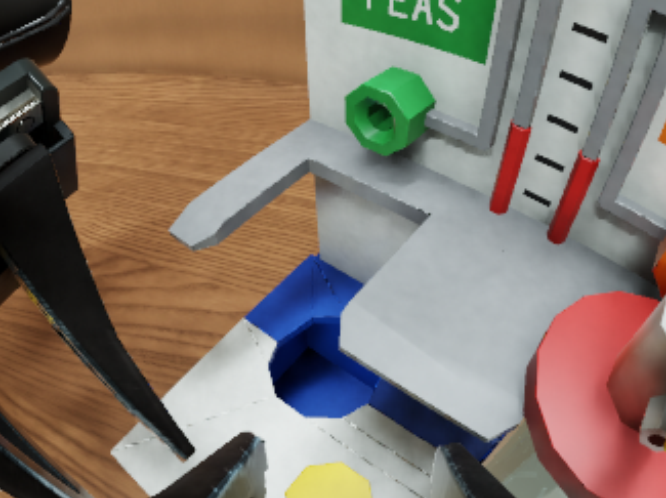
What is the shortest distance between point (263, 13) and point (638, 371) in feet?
1.44

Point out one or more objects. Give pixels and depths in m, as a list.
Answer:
- stopper (664, 421): 0.057 m
- yellow-knobbed rod (337, 492): 0.082 m

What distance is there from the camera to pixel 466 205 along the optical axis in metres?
0.12

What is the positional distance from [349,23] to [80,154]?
37.2 centimetres

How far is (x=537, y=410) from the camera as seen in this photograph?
0.08 metres

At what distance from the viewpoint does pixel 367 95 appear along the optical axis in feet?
0.38

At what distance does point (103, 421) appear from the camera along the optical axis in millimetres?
222

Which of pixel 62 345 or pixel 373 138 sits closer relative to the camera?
pixel 373 138

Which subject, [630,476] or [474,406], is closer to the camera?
[630,476]

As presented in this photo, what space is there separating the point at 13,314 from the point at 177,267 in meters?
0.13

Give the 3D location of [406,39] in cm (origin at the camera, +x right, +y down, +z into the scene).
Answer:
(1.8, -5.5, 11.3)

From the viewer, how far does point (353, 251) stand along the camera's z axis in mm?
188

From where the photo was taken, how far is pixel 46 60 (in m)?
0.17

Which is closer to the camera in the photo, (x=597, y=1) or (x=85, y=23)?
(x=597, y=1)

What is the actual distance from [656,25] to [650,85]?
13 millimetres

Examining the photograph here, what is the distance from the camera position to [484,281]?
10.6 centimetres

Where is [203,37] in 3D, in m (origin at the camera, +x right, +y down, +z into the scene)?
(-0.138, -0.224, 0.448)

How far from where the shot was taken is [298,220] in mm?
320
